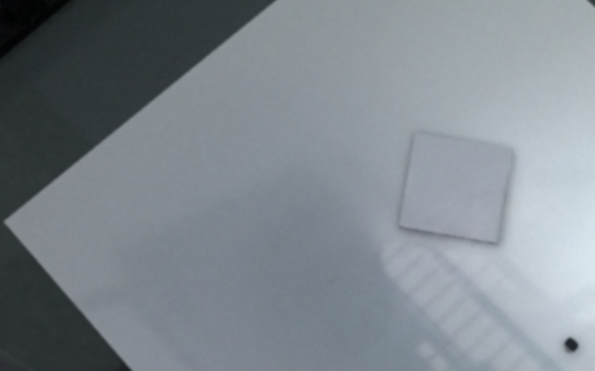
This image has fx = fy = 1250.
need distance pixel [594, 137] to the white board at [448, 193]
[metres] Number only.
0.21
What distance is there between pixel [375, 126] and pixel [482, 323], in metres? Number only.
0.31
Quick one: depth of the white board at [448, 193], in metres? Number only.
1.66
Looking at this photo, what's the depth of pixel [356, 279], in metres? Number only.
1.64
camera to pixel [375, 126] distance pls
[metres] Number only.
1.71
